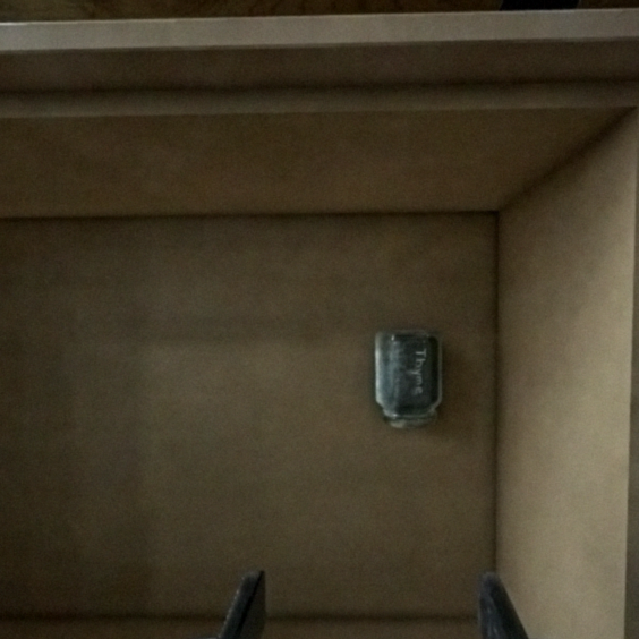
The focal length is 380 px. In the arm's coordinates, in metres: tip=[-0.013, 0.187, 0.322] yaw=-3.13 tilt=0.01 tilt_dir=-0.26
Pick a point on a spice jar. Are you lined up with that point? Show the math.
Spice jar: pixel (419, 355)
Where the gripper would land: (372, 402)
Error right in the image ≈ 0.044 m
Error up in the image ≈ 0.059 m
Image right, in the arm's axes = (cos(yaw), sin(yaw)) = (cos(-3.13), sin(-3.13)) = (-1.000, -0.012)
Image up, in the arm's axes = (-sin(yaw), cos(yaw)) = (0.012, -1.000)
Move = error right · image right + error up · image up = 0.044 · (-1.000, -0.012) + 0.059 · (0.012, -1.000) = (-0.043, -0.060) m
Goal = tip + move = (-0.013, 0.187) + (-0.043, -0.060) = (-0.056, 0.127) m
Distance to move = √((-0.043)² + (-0.060)²) = 0.074 m
Lined up (within 0.02 m)? 0.074 ≥ 0.02, so no
